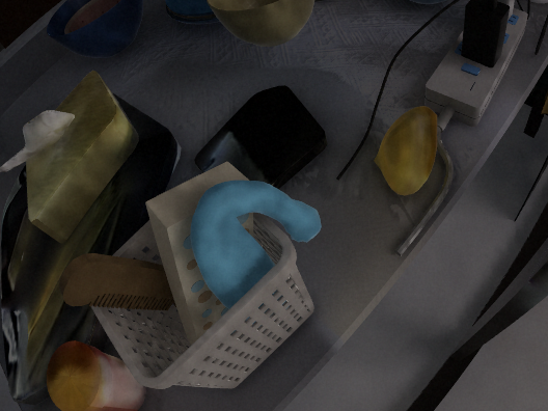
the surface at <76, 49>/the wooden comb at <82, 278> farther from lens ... surface at <76, 49>
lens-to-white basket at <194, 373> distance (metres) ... 0.22
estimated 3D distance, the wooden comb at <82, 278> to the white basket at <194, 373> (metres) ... 0.08
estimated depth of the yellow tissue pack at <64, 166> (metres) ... 0.35
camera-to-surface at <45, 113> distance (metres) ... 0.33
